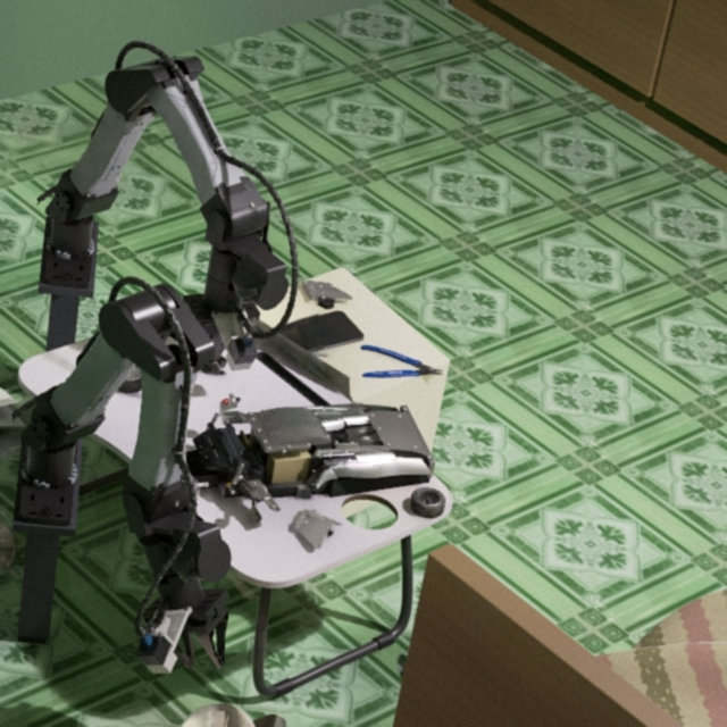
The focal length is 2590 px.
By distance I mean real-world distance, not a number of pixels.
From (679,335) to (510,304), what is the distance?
0.307 metres

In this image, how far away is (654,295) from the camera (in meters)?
4.726

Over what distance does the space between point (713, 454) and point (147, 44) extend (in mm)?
1251

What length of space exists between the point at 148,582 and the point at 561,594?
2.076 feet

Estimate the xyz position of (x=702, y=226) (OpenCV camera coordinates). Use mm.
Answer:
(651, -263, 4970)

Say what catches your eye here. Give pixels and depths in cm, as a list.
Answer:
- grey angular panel (319,529): 353.6 cm
- blue handled flush cutters (423,367): 397.4 cm
- loose wheel (427,496): 362.5 cm

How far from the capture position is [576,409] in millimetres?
4375

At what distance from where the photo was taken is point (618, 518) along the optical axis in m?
4.131

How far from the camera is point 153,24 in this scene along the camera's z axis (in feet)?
16.892

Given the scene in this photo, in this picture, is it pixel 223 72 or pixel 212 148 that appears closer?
pixel 212 148

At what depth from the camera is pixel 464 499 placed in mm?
4112

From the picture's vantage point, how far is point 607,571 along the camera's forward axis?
4009mm

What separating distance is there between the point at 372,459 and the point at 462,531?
46.4cm

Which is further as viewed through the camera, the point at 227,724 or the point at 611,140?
the point at 611,140

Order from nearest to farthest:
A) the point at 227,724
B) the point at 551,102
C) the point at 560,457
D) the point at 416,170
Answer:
the point at 227,724
the point at 560,457
the point at 416,170
the point at 551,102

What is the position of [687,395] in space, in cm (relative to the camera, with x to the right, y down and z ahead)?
(55.9, 5.6, 446.3)

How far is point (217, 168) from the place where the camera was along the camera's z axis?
3670mm

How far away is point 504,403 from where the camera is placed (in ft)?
14.294
